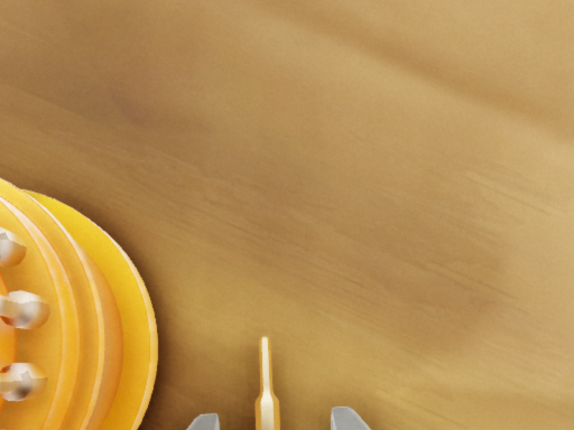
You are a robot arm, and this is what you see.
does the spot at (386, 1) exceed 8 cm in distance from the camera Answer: Yes
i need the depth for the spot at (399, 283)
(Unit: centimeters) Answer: ~12.8 cm
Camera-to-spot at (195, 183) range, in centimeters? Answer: ~13.1 cm
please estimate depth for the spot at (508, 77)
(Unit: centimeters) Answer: ~13.6 cm
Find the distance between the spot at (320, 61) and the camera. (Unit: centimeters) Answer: ~13.6 cm
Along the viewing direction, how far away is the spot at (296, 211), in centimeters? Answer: ~13.0 cm
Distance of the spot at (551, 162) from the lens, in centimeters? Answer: ~13.3 cm
